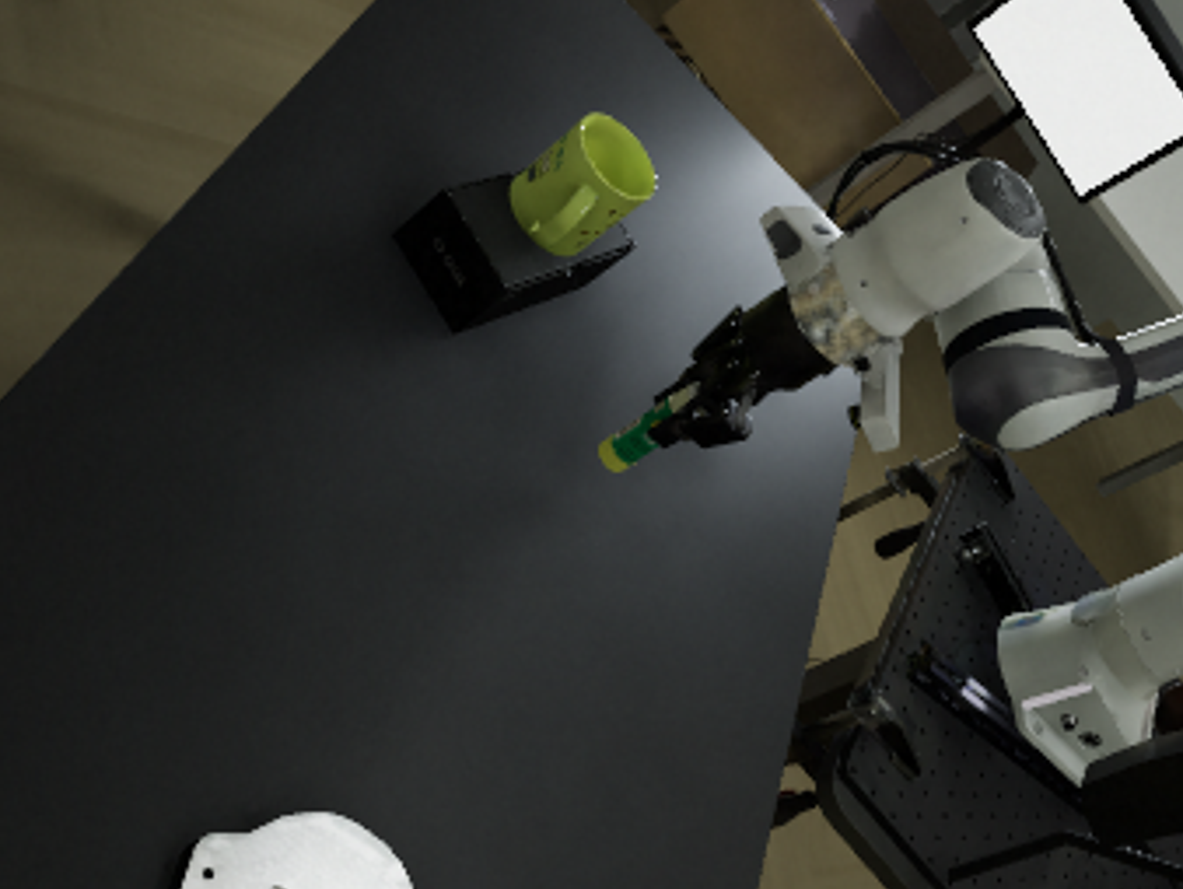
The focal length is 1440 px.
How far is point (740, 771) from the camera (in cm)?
124.5
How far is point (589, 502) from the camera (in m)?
1.255
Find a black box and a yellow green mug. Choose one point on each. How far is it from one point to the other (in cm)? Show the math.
Black box: pixel (481, 215), depth ≈ 119.6 cm
Yellow green mug: pixel (554, 208), depth ≈ 120.4 cm
Difference in the image plane ≈ 6.1 cm
Depth difference = 120.4 − 119.6 = 0.8 cm
Straight-line distance = √(difference in the image plane² + depth difference²) = √(6.1² + 0.8²) = 6.2 cm
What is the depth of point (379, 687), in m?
1.008
